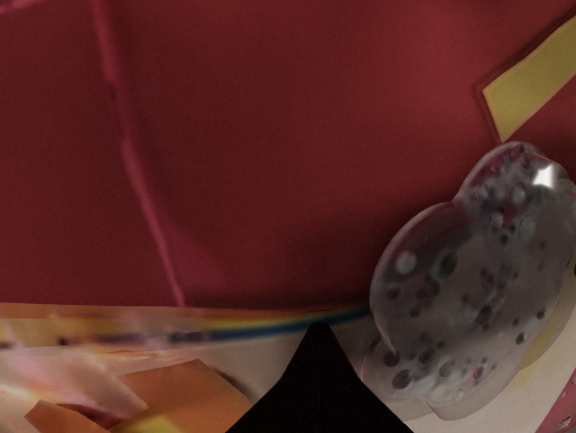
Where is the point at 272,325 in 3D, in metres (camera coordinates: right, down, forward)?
(-0.004, 0.028, 0.106)

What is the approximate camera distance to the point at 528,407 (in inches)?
7.71

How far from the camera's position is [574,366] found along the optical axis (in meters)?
0.199

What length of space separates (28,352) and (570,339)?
9.15 inches

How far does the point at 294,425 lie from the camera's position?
59mm

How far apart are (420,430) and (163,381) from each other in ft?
0.379

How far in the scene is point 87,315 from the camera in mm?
88

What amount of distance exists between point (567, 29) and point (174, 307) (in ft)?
0.441

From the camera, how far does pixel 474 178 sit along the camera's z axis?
10.5 centimetres

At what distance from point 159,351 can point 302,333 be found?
0.123ft

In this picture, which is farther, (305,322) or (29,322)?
(305,322)

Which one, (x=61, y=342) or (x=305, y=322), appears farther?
(x=305, y=322)

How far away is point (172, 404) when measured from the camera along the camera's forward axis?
103 mm

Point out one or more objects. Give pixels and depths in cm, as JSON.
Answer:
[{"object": "long yellow paper strip", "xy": [505, 107], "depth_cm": 10.1}]

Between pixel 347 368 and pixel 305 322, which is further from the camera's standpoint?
pixel 305 322

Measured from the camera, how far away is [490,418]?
180mm

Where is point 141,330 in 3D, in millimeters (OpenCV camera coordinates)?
(-35, 27, 94)

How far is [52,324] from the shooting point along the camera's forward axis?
86 mm
